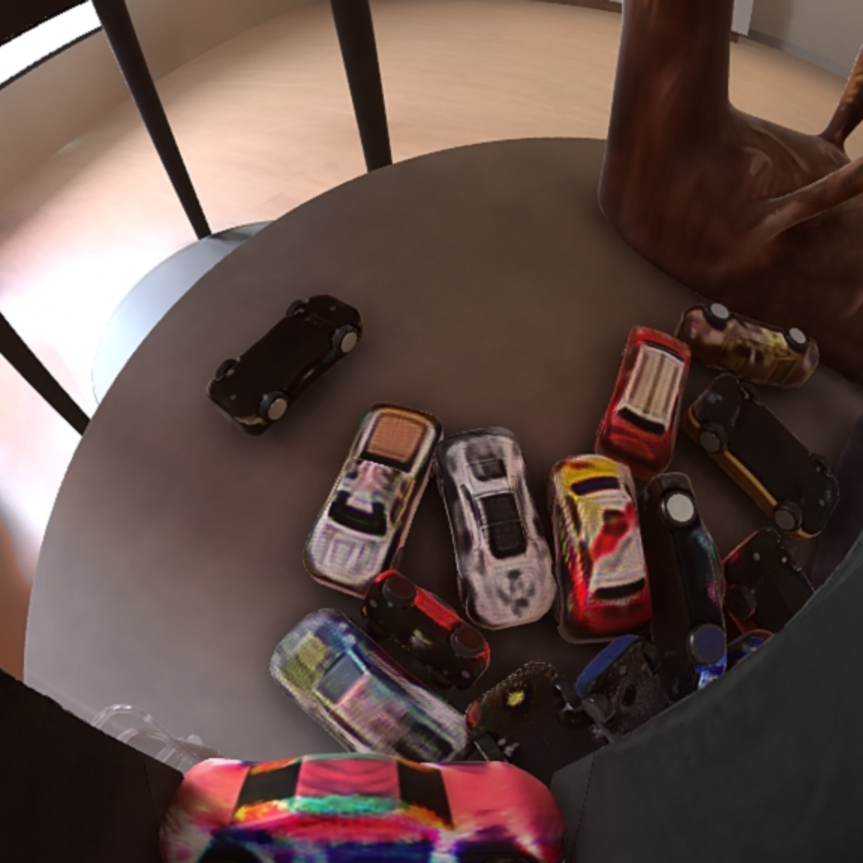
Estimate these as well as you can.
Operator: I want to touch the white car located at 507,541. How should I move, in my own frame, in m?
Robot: 0.041 meters to the right, then 0.032 meters up, then 0.069 meters forward
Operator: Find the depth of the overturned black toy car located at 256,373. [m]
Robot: 0.190 meters
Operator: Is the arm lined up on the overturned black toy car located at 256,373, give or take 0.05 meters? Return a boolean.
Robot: false
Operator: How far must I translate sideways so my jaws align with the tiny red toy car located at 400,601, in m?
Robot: 0.009 meters to the right
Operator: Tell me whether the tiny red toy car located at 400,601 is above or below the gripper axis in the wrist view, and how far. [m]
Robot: 0.017 meters up
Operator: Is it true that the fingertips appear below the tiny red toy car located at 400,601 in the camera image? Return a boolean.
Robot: true
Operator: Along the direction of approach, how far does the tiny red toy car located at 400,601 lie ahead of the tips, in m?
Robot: 0.062 meters
